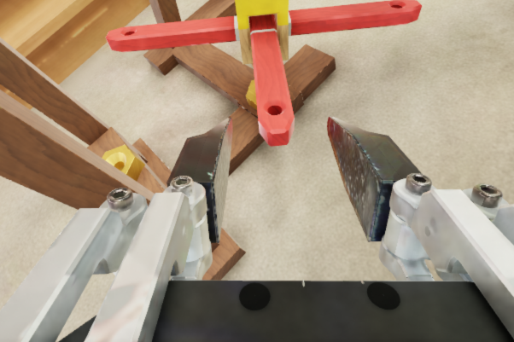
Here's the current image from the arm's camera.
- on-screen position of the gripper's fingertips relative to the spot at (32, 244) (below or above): above
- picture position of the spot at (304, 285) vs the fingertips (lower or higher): lower
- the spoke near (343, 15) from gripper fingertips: 4.9 inches
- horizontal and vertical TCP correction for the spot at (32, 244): 8.7 inches to the left / 6.5 inches down
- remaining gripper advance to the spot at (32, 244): 3.7 inches
